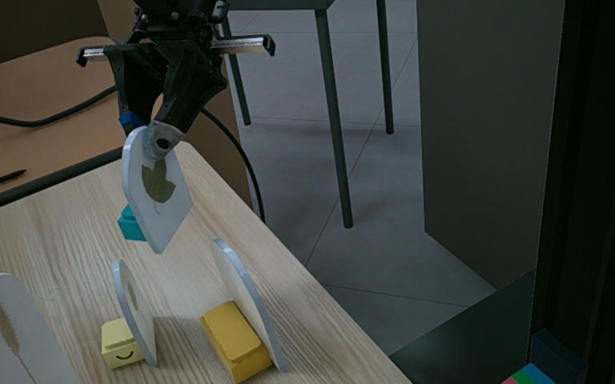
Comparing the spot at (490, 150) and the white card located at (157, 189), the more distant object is the spot at (490, 150).
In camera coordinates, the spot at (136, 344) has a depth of 493 mm.
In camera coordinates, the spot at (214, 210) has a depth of 656 mm.
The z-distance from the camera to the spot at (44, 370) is 430 mm.
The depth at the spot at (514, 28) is 1061 mm.
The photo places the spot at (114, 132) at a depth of 811 mm.
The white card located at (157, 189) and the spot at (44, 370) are 148 mm apart.
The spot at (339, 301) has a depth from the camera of 1546 mm.
